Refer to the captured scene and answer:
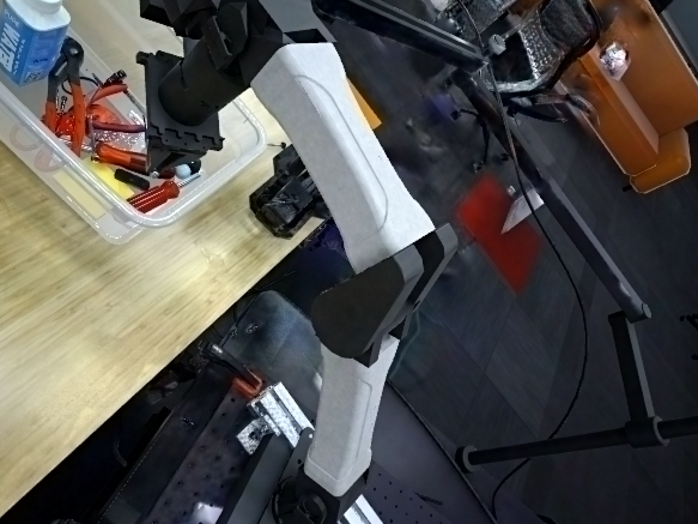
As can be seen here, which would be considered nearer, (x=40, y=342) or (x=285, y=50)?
(x=285, y=50)

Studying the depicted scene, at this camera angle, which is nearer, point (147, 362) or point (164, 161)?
point (164, 161)

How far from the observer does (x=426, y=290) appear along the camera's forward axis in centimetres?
46.5

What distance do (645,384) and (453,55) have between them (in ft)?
1.85

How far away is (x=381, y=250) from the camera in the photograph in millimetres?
395

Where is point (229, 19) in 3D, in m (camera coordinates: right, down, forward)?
(-0.093, -0.188, 0.401)

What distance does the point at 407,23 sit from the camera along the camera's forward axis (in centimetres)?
62.9

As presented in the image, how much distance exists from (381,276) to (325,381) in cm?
16.9

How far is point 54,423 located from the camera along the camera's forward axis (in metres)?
0.58

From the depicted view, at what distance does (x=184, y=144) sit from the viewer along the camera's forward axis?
545 mm

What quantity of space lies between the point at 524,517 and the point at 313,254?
48.58 inches

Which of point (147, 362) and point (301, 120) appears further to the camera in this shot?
point (147, 362)

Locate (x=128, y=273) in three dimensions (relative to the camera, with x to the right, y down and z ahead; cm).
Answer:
(-29.9, 1.6, 70.0)

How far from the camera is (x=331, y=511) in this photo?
56.6cm

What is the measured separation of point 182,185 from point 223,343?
248mm

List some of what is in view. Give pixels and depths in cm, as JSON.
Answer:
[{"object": "red handled pliers", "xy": [76, 58], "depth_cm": 74.7}, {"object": "red screwdriver", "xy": [149, 202], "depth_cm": 72.8}]

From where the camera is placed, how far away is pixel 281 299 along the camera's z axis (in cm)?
86.4

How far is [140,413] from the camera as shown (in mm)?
1392
